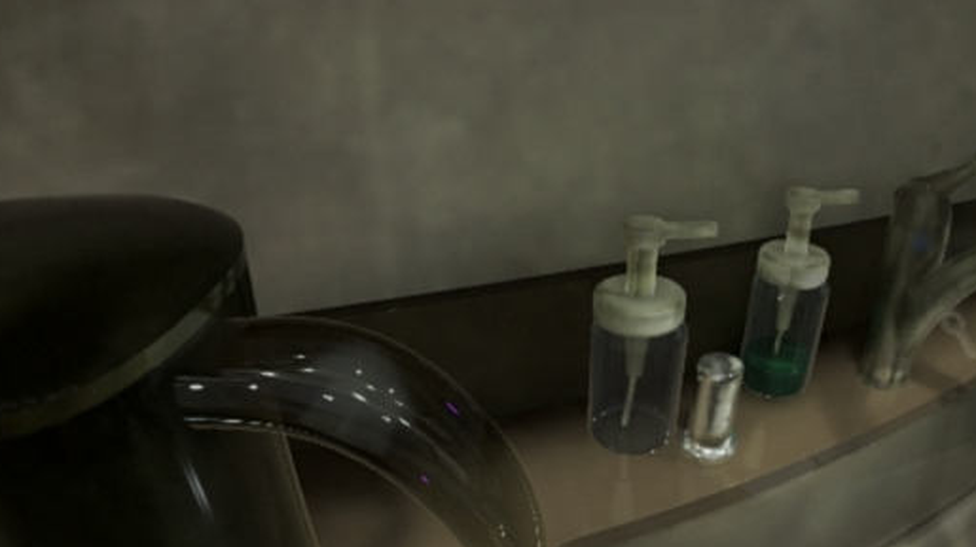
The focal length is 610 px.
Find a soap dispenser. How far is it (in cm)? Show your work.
Pixel: (620, 343)
Edge pixels: (593, 322), (687, 342)
Apparent size = √((687 - 593)² + (342 - 322)²) = 96 px
Actual size ≈ 6.2 cm
Depth = focal length × actual size / apparent size = 610 × 6.2 / 96 = 39.4 cm
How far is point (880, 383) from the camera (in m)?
0.46
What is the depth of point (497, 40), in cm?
36.2
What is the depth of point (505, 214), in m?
0.41
